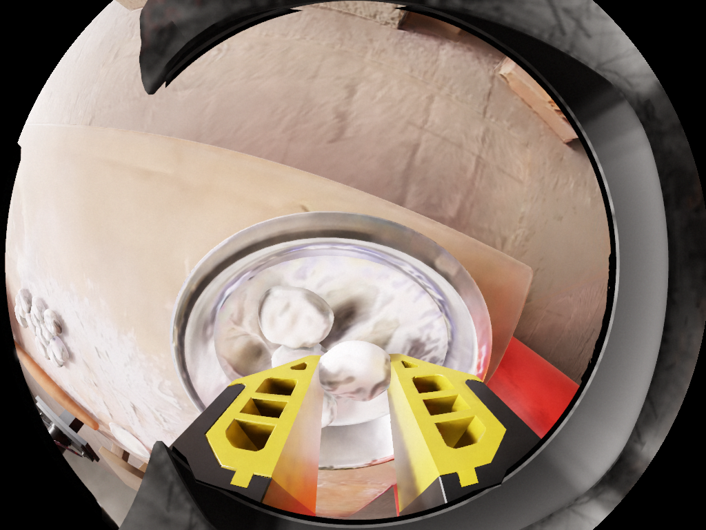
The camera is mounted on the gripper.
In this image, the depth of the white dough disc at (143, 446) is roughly 6.5 in.
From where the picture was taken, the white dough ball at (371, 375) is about 3.2 in away.
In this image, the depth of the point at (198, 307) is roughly 3.3 in.
